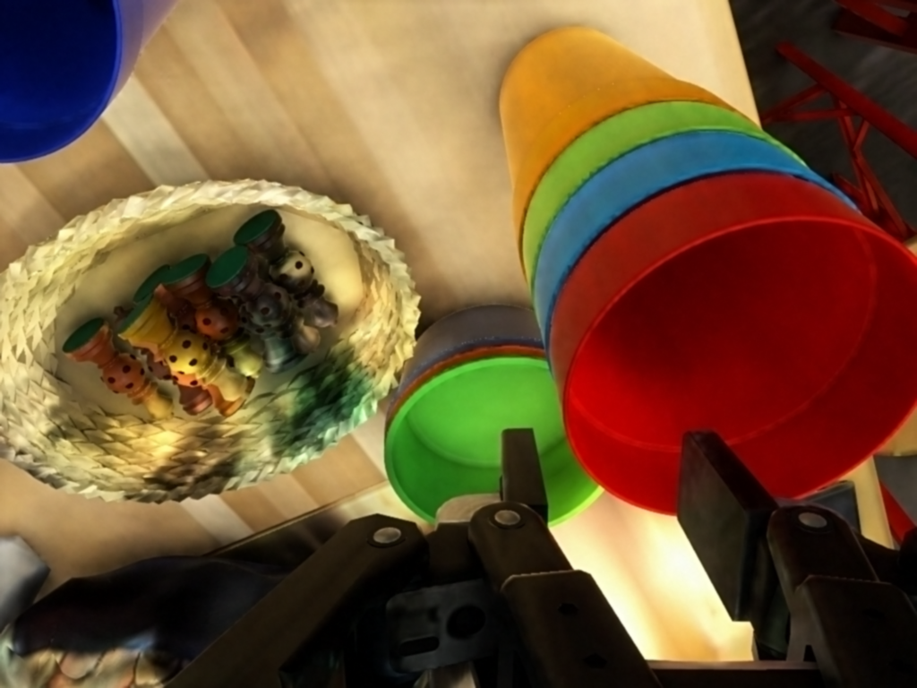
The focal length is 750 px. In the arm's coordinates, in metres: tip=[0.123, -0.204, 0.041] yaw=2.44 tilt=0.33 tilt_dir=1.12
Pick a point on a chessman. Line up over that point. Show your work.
Chessman: pixel (308, 296)
Going straight down, the gripper lands at: (552, 303)
Error right in the picture ≈ -0.096 m
Error up in the picture ≈ -0.089 m
Picture right, in the arm's axes = (cos(yaw), sin(yaw)) = (cos(2.44), sin(2.44)) = (-0.764, 0.645)
Picture up, in the arm's axes = (-sin(yaw), cos(yaw)) = (-0.645, -0.764)
Move = error right × picture right + error up × picture up = -0.096 × (-0.764, 0.645) + (-0.089) × (-0.645, -0.764) = (0.131, 0.006) m
Target = tip + move = (0.123, -0.204) + (0.131, 0.006) = (0.254, -0.198) m
Length of the move = √(0.131² + 0.006²) = 0.131 m
Lined up before moving (within 0.02 m)? 0.131 ≥ 0.02, so no
